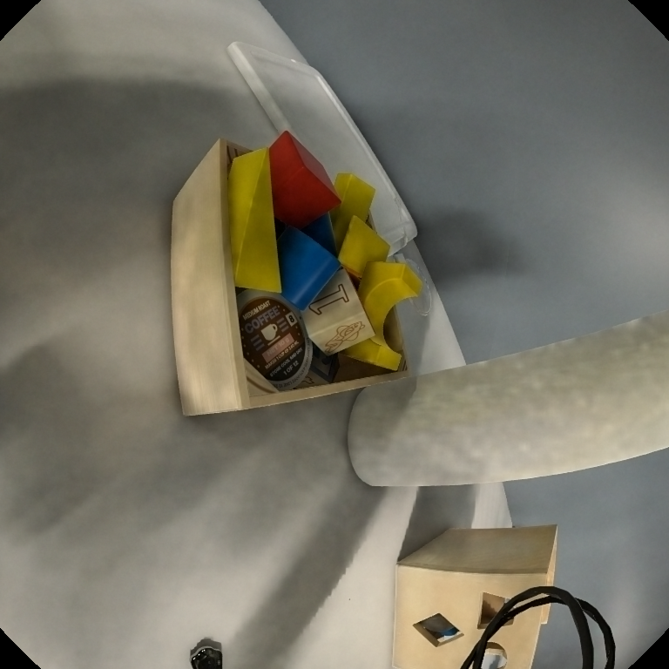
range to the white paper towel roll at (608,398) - 11.4 centimetres
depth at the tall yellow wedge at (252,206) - 11.1 centimetres
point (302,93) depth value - 31.3 centimetres
